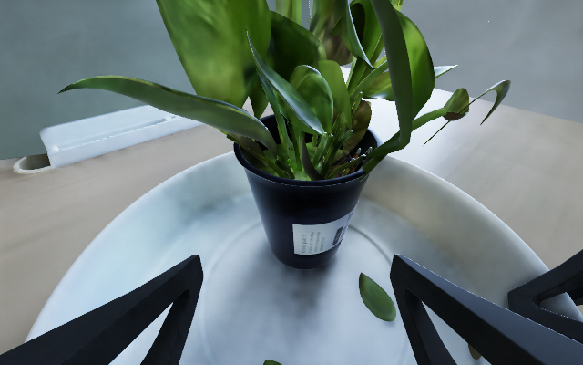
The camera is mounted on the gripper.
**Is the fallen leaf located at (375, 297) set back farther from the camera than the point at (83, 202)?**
nope

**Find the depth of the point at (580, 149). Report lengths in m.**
approximately 0.341 m

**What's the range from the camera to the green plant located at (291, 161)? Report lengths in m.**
approximately 0.159 m

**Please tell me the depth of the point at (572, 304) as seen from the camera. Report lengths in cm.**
approximately 12.7 cm

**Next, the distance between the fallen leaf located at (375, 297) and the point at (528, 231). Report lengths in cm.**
approximately 17.8 cm

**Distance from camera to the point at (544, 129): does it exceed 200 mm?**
yep

